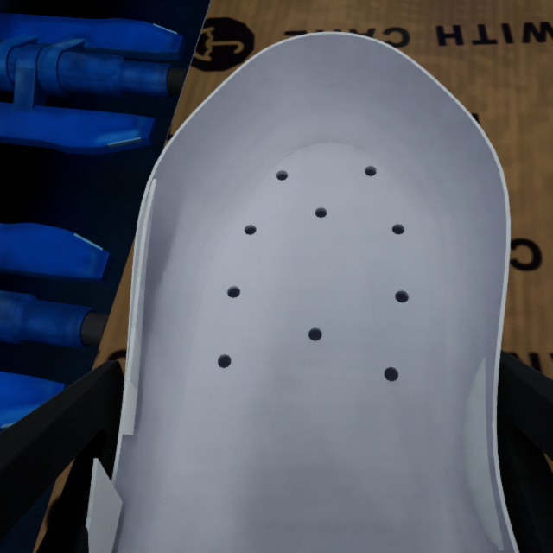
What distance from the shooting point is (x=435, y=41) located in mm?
226

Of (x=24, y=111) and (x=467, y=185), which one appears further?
(x=24, y=111)

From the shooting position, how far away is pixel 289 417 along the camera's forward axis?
0.380ft

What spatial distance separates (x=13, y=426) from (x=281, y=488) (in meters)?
0.055

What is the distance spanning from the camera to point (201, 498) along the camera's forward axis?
0.112 m

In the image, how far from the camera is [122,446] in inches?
4.17

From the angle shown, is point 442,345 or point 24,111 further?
point 24,111

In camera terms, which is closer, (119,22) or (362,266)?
(362,266)

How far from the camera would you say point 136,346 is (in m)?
0.108

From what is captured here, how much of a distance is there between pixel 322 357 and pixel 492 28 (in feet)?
0.606

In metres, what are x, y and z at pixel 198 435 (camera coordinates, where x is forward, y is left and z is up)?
(0.116, 0.017, -0.035)

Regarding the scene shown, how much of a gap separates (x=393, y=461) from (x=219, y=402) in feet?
0.130

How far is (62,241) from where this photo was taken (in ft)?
0.804

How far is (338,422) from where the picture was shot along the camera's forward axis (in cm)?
11.5

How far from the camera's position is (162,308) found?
0.122 meters

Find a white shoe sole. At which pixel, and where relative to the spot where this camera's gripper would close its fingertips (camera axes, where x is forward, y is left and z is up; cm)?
(351,340), offset (0.5, -1.2, 0.7)

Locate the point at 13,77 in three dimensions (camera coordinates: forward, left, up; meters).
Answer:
(0.287, 0.144, 0.109)

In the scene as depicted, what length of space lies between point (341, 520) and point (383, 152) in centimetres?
9.4
